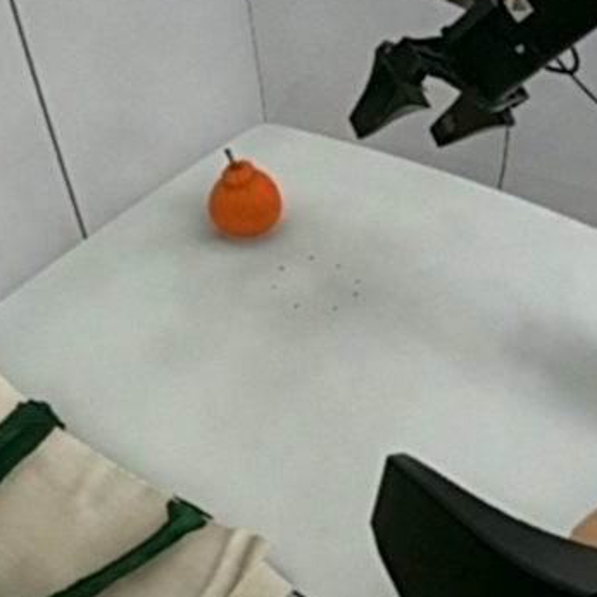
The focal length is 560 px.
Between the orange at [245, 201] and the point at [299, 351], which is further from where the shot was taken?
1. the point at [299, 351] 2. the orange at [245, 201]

2. the orange at [245, 201]

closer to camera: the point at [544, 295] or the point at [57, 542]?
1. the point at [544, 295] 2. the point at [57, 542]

2. the point at [57, 542]

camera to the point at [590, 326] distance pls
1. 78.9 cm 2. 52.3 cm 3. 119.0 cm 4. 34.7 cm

2. 52.3 cm

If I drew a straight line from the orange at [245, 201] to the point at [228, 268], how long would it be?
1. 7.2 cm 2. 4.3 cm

1. 7.2 cm

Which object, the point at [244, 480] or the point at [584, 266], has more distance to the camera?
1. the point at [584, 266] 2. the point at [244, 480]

1. the point at [584, 266]

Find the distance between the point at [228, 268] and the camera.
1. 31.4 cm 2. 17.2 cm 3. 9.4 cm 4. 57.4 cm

4. 57.4 cm

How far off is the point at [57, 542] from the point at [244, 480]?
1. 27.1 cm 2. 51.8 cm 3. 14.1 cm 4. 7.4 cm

3. 14.1 cm

